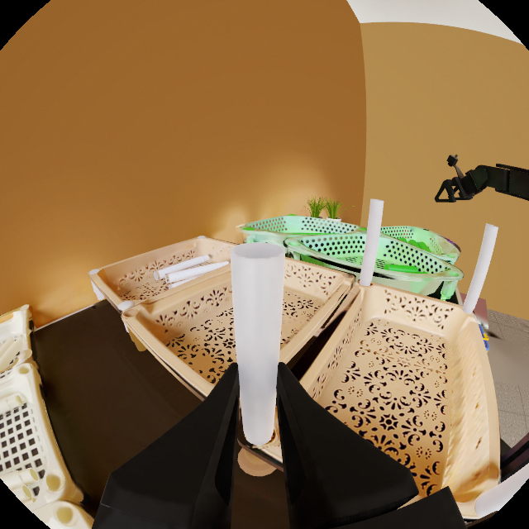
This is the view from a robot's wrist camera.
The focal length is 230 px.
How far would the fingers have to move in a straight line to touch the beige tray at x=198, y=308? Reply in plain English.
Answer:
Distance from the claw tips to the beige tray at x=198, y=308 is estimated at 0.248 metres.
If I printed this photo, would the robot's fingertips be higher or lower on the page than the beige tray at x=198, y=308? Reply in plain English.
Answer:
The robot's fingertips are lower in the photo.
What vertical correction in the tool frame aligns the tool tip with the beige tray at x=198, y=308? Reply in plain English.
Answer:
The TCP, moving up or down in the tool frame to center on the beige tray at x=198, y=308, needs to go 0.093 metres down.
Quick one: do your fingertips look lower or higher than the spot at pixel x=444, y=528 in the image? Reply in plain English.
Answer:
The fingertips are higher in the image.
